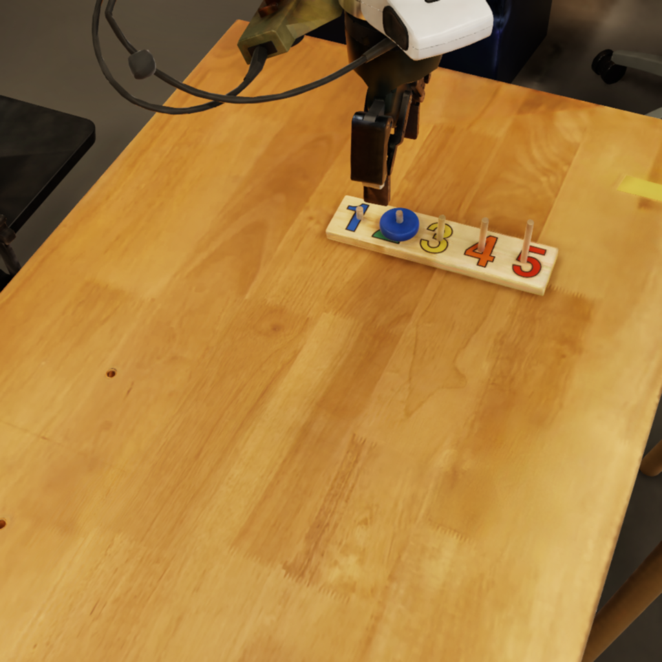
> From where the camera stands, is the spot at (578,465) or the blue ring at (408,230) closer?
spot at (578,465)
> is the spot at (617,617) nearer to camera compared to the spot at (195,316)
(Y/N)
N
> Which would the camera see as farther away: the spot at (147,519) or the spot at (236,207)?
spot at (236,207)
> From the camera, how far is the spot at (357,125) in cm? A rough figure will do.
72
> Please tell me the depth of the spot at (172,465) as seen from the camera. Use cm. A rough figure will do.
77
